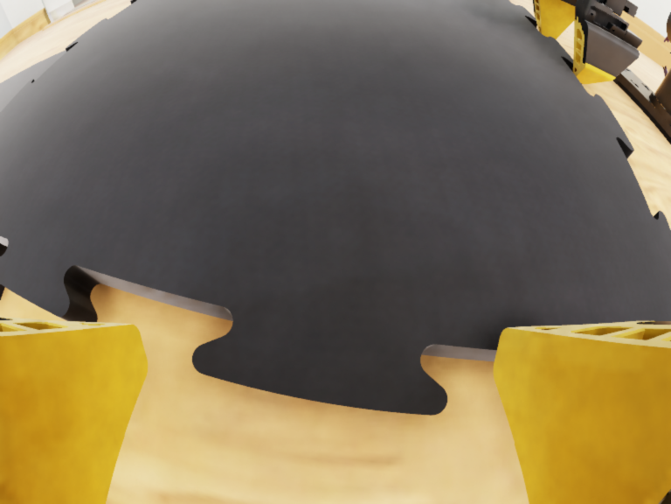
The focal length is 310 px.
For a straight-on approach to point [311, 411], what lateral and vertical repositioning does the gripper need first, in metres? Just the number. Use signs: + is left and up.
(0.003, -0.031)
Point [93, 70] vs point [497, 100], closer to tool tip?
point [497, 100]
